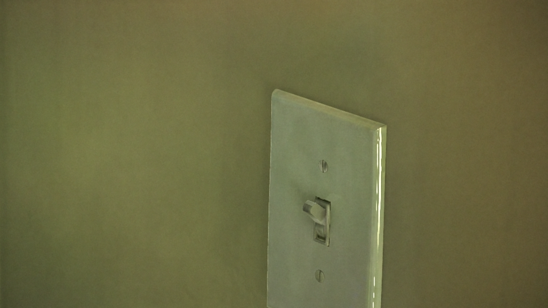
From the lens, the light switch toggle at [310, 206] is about 104 cm away.
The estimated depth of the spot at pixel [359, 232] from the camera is 103 cm.
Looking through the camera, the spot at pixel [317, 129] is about 104 cm away.
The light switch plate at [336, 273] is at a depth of 105 cm.
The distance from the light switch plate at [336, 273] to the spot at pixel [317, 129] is 8 cm.
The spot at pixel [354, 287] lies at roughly 105 cm from the camera.
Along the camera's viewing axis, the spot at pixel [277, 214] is 108 cm out.
